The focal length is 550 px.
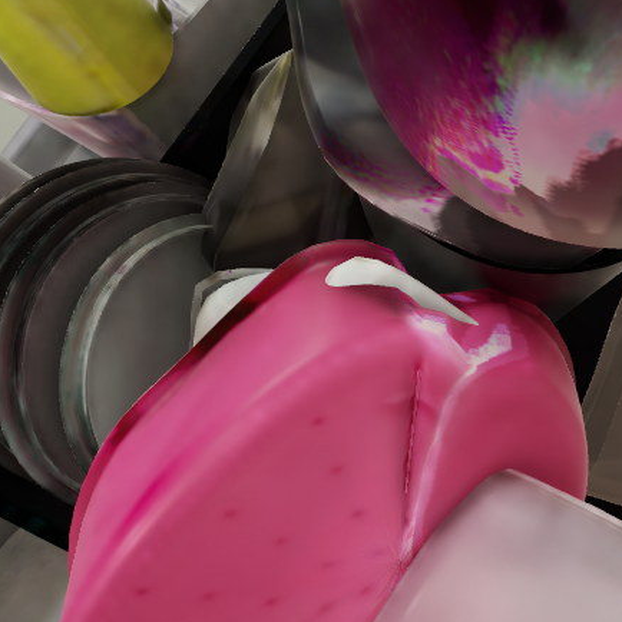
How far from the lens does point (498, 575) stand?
0.525 feet

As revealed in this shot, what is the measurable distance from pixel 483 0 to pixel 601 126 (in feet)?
0.105

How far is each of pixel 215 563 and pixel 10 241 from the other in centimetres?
17.8

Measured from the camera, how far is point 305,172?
0.286 meters

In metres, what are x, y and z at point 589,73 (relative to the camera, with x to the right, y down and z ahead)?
(0.051, -0.043, 0.091)

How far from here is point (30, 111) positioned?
361 mm

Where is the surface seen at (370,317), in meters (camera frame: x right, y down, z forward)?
(0.023, 0.002, 0.183)

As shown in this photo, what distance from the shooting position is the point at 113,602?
0.556 feet

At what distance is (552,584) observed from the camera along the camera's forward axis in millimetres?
149

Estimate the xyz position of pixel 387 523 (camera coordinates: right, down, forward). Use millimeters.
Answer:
(28, 70, 177)

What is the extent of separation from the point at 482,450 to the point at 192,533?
8.8 cm

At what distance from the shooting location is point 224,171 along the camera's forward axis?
0.332 m

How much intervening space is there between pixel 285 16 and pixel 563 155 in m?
0.285

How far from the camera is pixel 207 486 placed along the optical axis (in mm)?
165

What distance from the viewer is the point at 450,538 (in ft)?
0.573

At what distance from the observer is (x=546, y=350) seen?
0.667 ft
